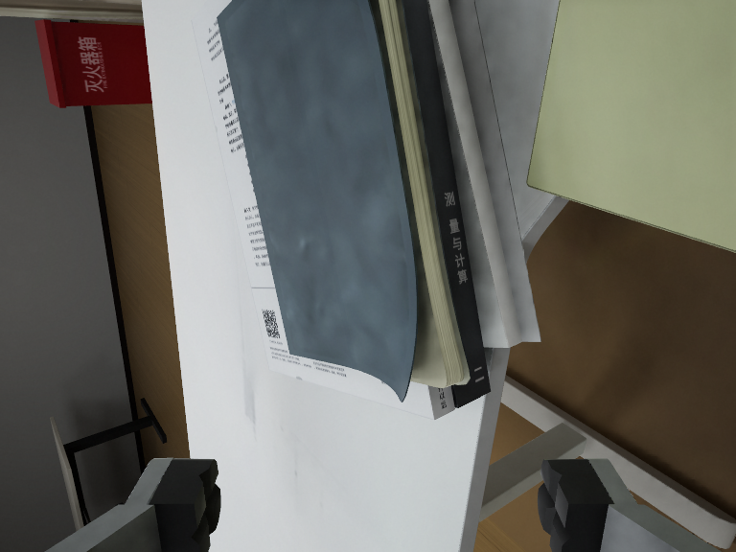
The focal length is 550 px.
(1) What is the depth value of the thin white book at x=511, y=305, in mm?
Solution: About 273 mm.
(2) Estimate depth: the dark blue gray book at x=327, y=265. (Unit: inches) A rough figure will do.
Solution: Close to 11 in.
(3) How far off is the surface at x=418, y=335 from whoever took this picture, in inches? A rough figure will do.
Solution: Close to 9 in.
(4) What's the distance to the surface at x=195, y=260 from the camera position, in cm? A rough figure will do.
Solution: Approximately 67 cm.
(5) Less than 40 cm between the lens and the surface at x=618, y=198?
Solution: yes
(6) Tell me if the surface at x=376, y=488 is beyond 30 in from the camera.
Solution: no
